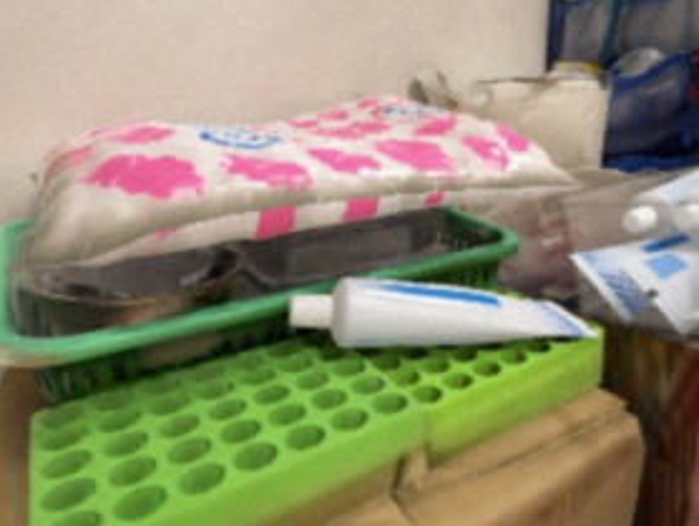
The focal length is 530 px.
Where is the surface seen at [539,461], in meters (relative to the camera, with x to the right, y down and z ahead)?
(0.097, 0.097, 0.255)

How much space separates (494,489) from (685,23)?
0.474 metres

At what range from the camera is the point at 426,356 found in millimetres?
301

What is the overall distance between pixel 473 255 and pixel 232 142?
0.167 metres

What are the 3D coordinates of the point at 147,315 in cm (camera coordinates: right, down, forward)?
(-8.7, 2.2, 26.5)

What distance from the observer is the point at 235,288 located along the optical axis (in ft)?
0.966

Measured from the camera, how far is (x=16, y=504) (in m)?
0.260

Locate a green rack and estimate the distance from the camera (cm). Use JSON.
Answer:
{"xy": [177, 514], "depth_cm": 19.3}

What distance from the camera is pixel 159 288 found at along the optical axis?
30.4 centimetres

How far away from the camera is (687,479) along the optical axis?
28.5cm

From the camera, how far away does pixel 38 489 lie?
0.214 meters

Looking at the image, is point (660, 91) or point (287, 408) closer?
point (287, 408)

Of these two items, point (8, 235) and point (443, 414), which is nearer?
point (443, 414)

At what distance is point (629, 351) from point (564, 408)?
0.060m

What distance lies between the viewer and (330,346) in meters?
0.297

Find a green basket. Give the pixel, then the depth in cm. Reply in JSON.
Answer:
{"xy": [33, 343], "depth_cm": 25.0}

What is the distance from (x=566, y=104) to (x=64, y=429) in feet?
1.438

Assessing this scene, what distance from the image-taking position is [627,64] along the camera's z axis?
514 mm

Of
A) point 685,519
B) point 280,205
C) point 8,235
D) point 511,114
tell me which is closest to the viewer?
point 280,205
